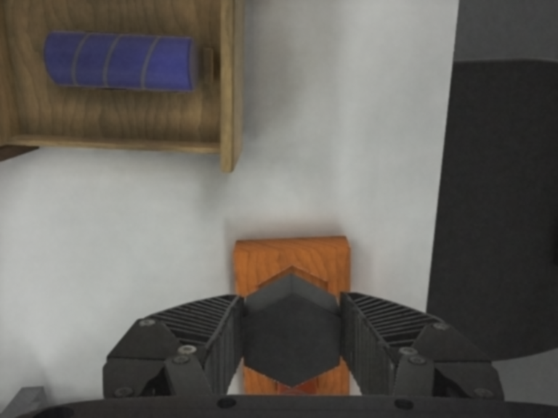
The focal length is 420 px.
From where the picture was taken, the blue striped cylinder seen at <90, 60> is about 186 mm away.
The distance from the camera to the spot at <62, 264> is 259 mm.
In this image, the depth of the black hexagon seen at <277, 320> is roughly 169 mm.
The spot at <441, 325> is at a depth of 135 mm.
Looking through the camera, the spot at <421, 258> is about 258 mm away.
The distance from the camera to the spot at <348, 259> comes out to 238 mm.
